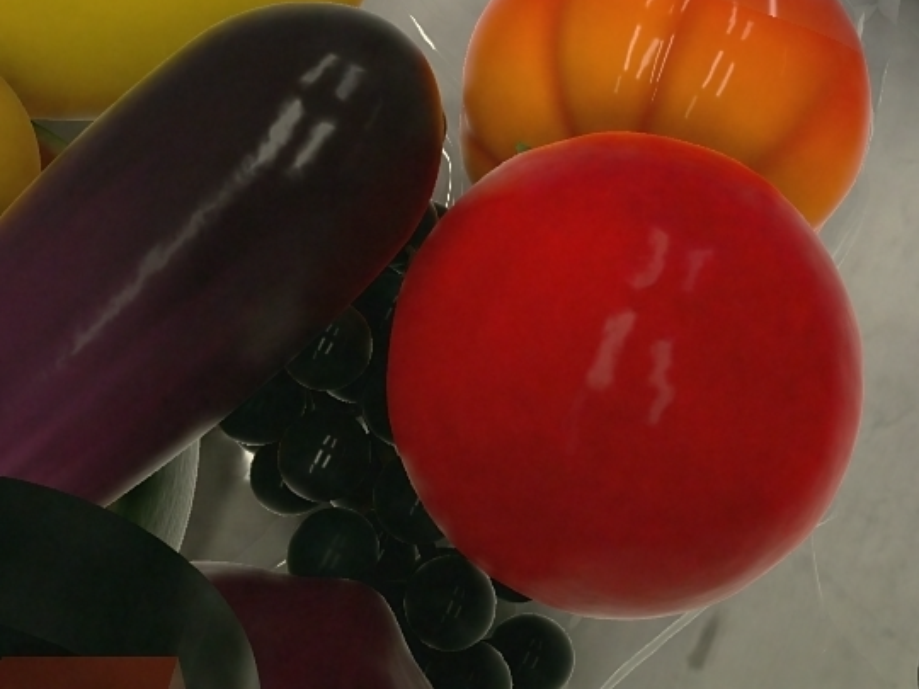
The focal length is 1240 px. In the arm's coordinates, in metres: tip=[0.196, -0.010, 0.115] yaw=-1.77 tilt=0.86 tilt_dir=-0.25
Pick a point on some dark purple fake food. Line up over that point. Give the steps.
Dark purple fake food: at (232, 252)
Going straight down, the gripper lands at: (514, 612)
Error right in the picture ≈ -0.042 m
Error up in the picture ≈ 0.045 m
Picture right, in the arm's axes = (cos(yaw), sin(yaw)) = (cos(-1.77), sin(-1.77)) = (-0.198, -0.980)
Picture up, in the arm's axes = (-sin(yaw), cos(yaw)) = (0.980, -0.198)
Move = error right × picture right + error up × picture up = -0.042 × (-0.198, -0.980) + 0.045 × (0.980, -0.198) = (0.052, 0.032) m
Goal = tip + move = (0.196, -0.010) + (0.052, 0.032) = (0.248, 0.022) m
Length of the move = √(0.052² + 0.032²) = 0.061 m
Lined up already (within 0.02 m)? 0.061 ≥ 0.02, so no
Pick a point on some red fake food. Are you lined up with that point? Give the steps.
Red fake food: at (543, 354)
Going straight down, the gripper lands at: (514, 612)
Error right in the picture ≈ 0.001 m
Error up in the picture ≈ 0.031 m
Picture right, in the arm's axes = (cos(yaw), sin(yaw)) = (cos(-1.77), sin(-1.77)) = (-0.198, -0.980)
Picture up, in the arm's axes = (-sin(yaw), cos(yaw)) = (0.980, -0.198)
Move = error right × picture right + error up × picture up = 0.001 × (-0.198, -0.980) + 0.031 × (0.980, -0.198) = (0.030, -0.007) m
Goal = tip + move = (0.196, -0.010) + (0.030, -0.007) = (0.226, -0.017) m
Length of the move = √(0.030² + (-0.007)²) = 0.031 m
Lined up (within 0.02 m)? 0.031 ≥ 0.02, so no
